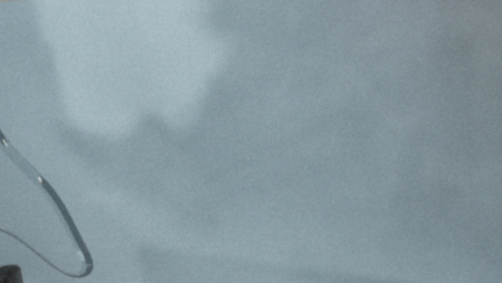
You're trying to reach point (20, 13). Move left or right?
Left.
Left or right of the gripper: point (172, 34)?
Left.
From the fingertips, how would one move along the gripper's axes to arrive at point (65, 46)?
3.8 cm to the left / 3.7 cm up / 1.4 cm forward.
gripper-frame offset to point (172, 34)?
2.0 cm to the left / 4.0 cm up / 0.8 cm forward.
